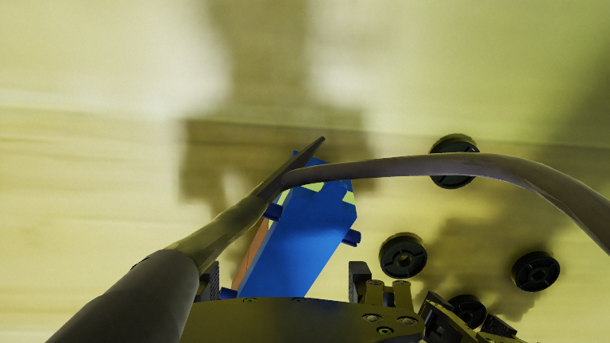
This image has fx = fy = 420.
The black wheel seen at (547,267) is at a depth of 0.247m.
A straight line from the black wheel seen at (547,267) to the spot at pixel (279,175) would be 0.232m long.
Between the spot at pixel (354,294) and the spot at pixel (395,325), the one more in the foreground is the spot at pixel (395,325).
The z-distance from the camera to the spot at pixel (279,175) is 0.077m.
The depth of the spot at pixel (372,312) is 0.130m.
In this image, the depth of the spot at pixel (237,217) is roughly 0.066m.
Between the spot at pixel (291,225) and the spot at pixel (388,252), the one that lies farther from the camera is the spot at pixel (388,252).
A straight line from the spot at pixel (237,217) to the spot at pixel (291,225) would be 0.119m long.
